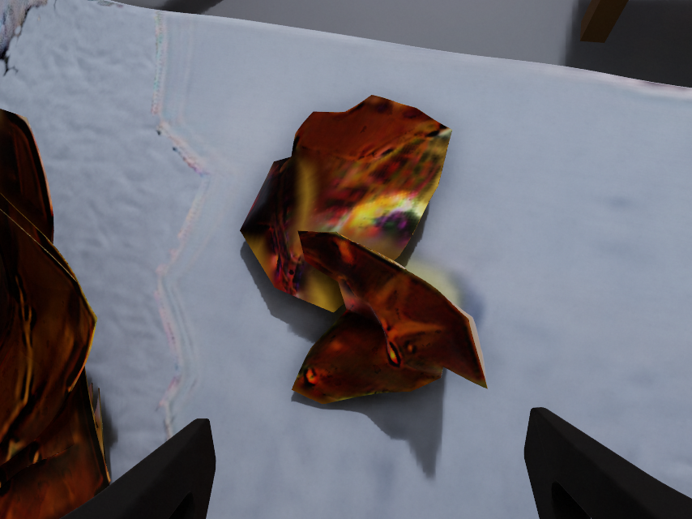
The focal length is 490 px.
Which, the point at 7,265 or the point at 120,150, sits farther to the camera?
the point at 120,150

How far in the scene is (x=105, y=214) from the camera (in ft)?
0.79

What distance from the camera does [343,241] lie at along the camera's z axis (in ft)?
0.56

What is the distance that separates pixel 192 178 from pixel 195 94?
1.85 inches

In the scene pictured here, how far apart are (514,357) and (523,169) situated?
85 millimetres

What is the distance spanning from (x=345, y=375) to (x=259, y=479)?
0.06 metres

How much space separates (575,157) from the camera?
0.22 meters

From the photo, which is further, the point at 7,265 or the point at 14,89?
the point at 14,89

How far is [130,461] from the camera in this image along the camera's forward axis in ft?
0.69

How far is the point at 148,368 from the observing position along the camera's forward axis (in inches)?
8.60

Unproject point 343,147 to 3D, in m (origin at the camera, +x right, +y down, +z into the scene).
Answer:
(-0.001, -0.047, 0.204)

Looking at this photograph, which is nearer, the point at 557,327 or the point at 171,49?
the point at 557,327

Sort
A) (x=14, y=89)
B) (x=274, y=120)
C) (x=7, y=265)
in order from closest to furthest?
(x=7, y=265), (x=274, y=120), (x=14, y=89)

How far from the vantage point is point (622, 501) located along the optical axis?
0.07 meters

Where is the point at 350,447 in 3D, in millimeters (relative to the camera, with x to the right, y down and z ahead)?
(2, 76, 199)

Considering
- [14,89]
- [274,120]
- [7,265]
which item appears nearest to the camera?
[7,265]

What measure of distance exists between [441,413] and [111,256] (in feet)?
0.55

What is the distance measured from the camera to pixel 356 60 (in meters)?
0.24

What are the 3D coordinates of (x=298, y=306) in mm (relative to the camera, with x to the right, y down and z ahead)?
(-21, 21, 217)

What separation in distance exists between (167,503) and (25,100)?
0.26 metres

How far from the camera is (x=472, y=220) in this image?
0.22 m

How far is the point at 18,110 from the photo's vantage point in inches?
10.34

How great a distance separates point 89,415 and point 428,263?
14.4 cm
